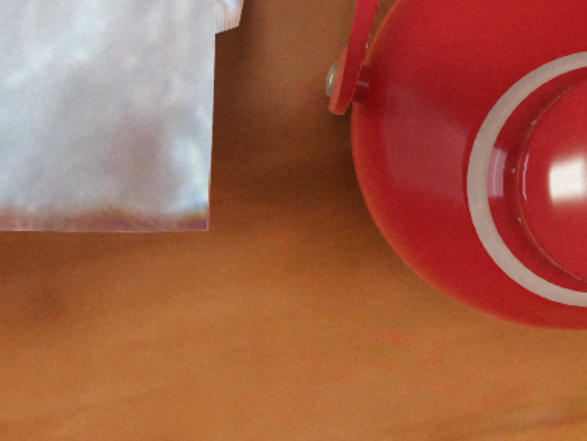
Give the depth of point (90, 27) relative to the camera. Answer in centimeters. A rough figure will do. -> 19 cm
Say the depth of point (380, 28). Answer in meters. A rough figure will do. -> 0.29 m
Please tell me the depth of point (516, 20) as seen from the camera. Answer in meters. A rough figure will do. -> 0.26 m
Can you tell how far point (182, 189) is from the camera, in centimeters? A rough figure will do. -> 19 cm
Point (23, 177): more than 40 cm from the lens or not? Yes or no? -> no
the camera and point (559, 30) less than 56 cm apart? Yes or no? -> yes
